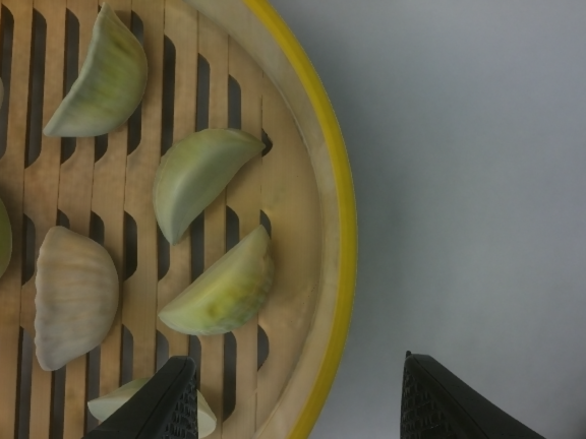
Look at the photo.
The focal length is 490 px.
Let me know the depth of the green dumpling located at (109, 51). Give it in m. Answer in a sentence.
The green dumpling located at (109, 51) lies at roughly 0.183 m from the camera.
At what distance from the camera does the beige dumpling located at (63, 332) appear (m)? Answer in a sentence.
The z-distance from the camera to the beige dumpling located at (63, 332) is 0.180 m.
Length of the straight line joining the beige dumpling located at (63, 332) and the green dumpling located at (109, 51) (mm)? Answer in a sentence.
The beige dumpling located at (63, 332) and the green dumpling located at (109, 51) are 108 mm apart.
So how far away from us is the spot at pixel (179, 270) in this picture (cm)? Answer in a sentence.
The depth of the spot at pixel (179, 270) is 20.2 cm.
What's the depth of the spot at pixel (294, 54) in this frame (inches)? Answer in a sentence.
The spot at pixel (294, 54) appears at a camera distance of 6.4 in.
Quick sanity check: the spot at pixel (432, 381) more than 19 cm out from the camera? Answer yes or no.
no
